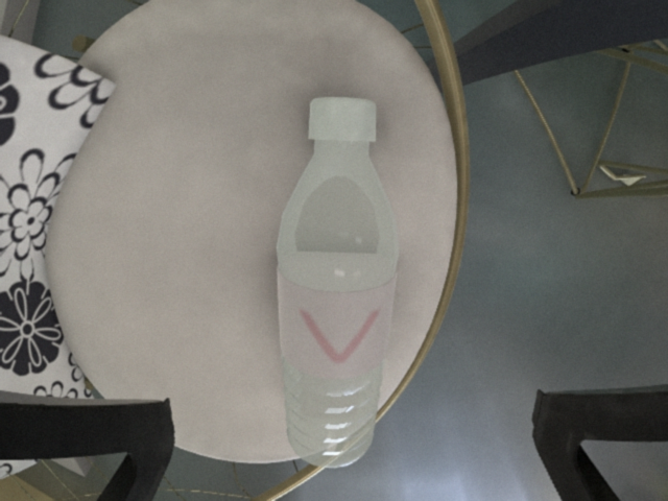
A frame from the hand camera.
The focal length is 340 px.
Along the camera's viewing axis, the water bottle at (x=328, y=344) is 16.6 cm out.
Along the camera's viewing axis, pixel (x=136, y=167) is 18.8 cm out.
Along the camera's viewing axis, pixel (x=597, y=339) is 82.5 cm out.
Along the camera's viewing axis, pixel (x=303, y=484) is 104.5 cm out.
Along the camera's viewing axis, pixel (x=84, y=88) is 15.6 cm out.
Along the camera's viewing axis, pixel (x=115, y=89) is 17.1 cm out.
